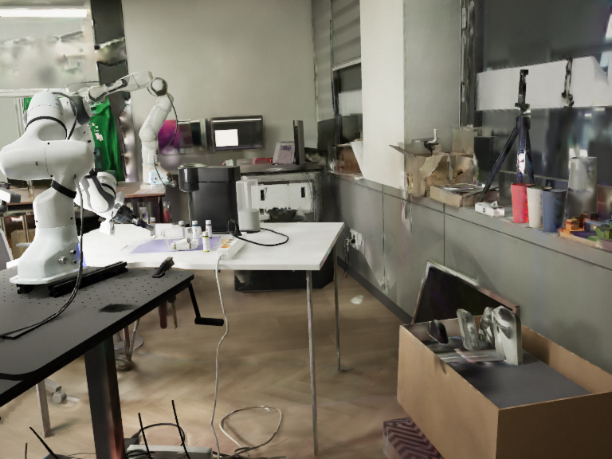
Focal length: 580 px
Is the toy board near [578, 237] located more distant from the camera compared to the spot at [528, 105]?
no
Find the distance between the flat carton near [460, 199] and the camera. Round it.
2.7 m
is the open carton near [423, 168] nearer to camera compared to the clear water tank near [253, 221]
no
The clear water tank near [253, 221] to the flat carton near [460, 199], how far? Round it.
0.9 m
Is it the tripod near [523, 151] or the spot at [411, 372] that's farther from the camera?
the tripod near [523, 151]
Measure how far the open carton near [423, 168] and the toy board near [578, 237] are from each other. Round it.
1.2 m
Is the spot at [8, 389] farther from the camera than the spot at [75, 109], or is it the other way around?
the spot at [75, 109]
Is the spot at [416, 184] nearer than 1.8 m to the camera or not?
no
